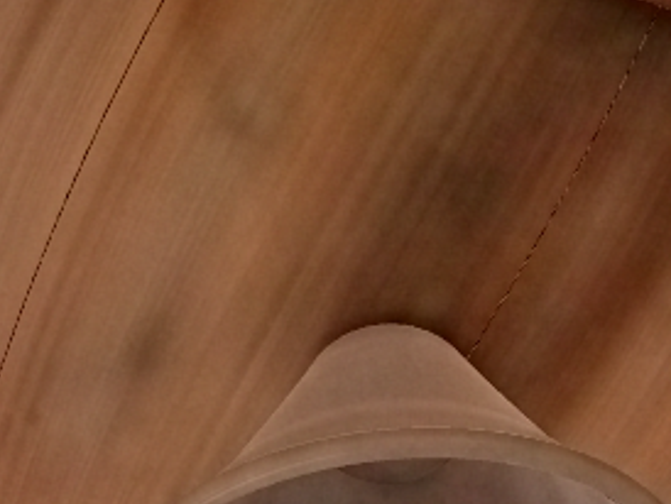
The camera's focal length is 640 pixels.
Say how much deeper pixel (623, 302) sits than pixel (393, 407). Answer in mm.
102 millimeters
Depth reading at pixel (348, 99) (mm)?
201 millimeters
Tell me how far into the scene pixel (219, 282) sits, measured from the camera. Answer in mm.
214 millimeters
Could you estimate how far pixel (549, 204) is from the camera (mm)?
204 millimeters
How far does pixel (189, 343) lie from the point of view of this shot (mm)?
218 millimeters
Can you tell how far pixel (179, 400) is from the camera (mm)?
223 millimeters
